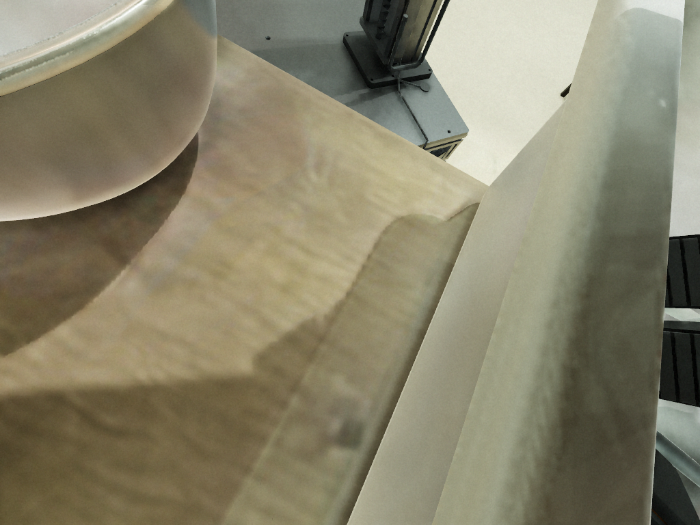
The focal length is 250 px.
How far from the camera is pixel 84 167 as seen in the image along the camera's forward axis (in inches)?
2.55

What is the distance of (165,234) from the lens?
0.11m

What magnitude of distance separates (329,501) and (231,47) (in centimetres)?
22.3

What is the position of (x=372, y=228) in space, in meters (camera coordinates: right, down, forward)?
(0.011, -0.017, 0.126)

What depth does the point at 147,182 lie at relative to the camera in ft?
0.37

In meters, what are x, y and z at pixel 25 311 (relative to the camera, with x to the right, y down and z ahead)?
(-0.117, 0.018, 0.091)

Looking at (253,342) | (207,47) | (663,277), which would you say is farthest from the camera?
(253,342)

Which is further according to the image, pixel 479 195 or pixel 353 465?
pixel 479 195

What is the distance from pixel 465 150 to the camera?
3.796ft

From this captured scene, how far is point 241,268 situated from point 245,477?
7.7cm

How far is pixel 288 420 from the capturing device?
96 millimetres

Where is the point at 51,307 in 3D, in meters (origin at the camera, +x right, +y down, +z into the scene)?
(-0.110, 0.016, 0.093)

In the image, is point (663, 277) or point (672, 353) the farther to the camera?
point (672, 353)

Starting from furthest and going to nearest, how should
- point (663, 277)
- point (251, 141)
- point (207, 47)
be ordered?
point (251, 141), point (207, 47), point (663, 277)

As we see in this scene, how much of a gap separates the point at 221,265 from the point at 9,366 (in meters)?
0.07

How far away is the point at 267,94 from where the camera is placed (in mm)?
138

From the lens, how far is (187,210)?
112mm

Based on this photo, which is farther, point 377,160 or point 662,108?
point 377,160

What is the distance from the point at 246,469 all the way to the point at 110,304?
8.0 cm

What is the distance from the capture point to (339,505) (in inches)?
3.60

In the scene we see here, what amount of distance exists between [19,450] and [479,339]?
0.475 ft

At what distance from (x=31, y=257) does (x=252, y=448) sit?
111mm

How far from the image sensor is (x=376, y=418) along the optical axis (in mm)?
102
